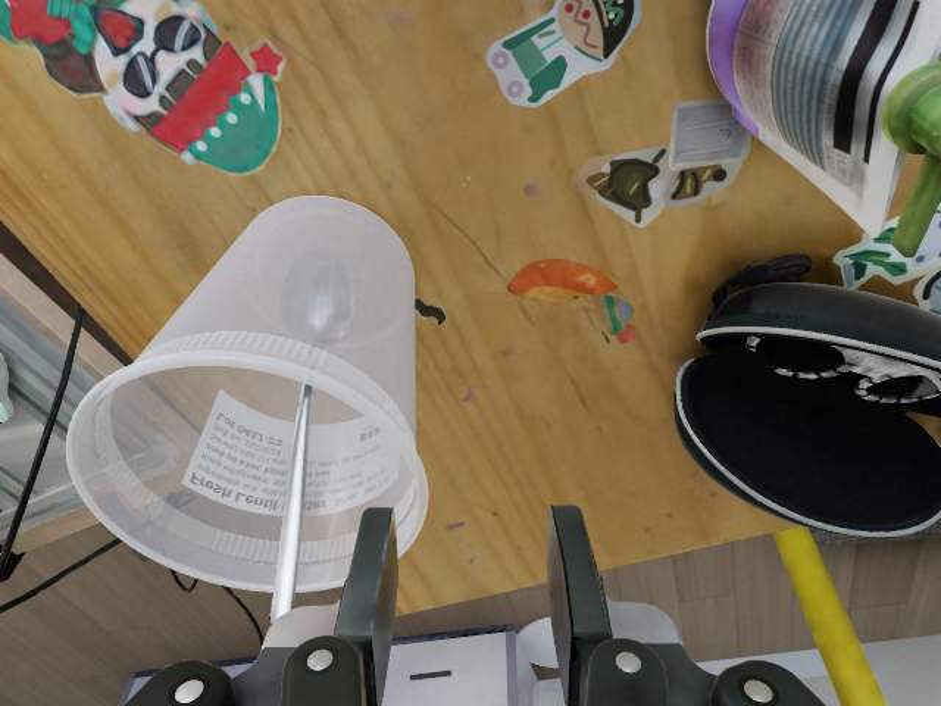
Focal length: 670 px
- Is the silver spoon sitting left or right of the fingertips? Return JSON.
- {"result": "left"}
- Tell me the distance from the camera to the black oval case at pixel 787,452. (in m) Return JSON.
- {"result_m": 0.366}
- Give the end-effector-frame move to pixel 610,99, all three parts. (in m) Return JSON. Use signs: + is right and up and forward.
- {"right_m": 0.057, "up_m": 0.083, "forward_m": 0.173}
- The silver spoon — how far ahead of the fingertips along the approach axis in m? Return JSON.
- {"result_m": 0.082}
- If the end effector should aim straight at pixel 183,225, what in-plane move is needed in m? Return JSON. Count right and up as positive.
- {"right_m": -0.136, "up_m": 0.026}
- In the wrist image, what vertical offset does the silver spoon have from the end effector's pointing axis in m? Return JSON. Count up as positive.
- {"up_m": -0.075}
